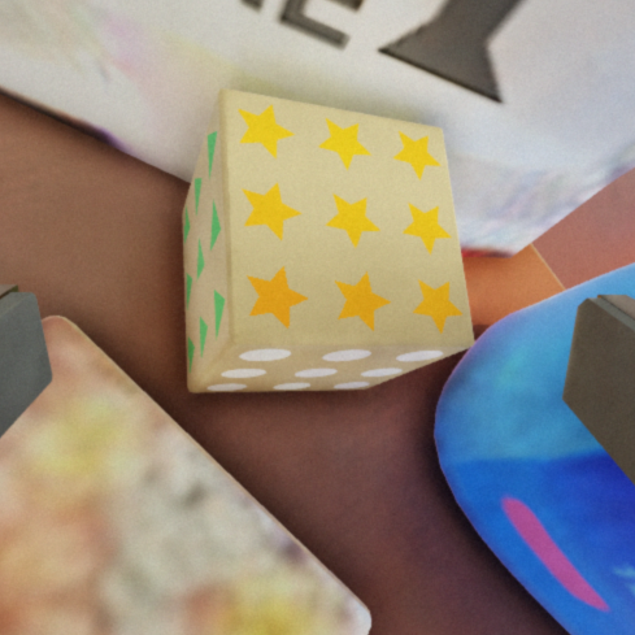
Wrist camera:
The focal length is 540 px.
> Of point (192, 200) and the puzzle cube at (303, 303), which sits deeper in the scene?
point (192, 200)
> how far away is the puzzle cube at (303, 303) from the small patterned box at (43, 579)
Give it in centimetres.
7.4
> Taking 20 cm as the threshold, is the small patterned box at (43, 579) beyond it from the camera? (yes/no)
no
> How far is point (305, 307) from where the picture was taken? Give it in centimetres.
10.2
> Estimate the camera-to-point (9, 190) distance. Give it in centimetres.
14.0
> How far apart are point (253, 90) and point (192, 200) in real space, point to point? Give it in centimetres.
3.0
